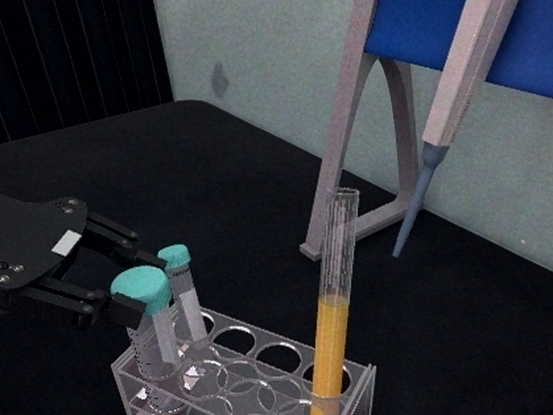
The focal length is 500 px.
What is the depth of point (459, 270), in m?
0.502
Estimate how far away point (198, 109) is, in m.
0.939
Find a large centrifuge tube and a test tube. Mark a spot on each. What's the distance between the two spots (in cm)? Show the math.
Large centrifuge tube: at (155, 336), depth: about 30.0 cm
Test tube: at (337, 267), depth: about 28.3 cm
Offset across the image: about 11.5 cm
Depth offset = 30.0 - 28.3 = 1.7 cm
Total distance = sqrt(offset across the image^2 + depth offset^2) = sqrt(11.5^2 + 1.7^2) = 11.6 cm
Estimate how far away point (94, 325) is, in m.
0.465
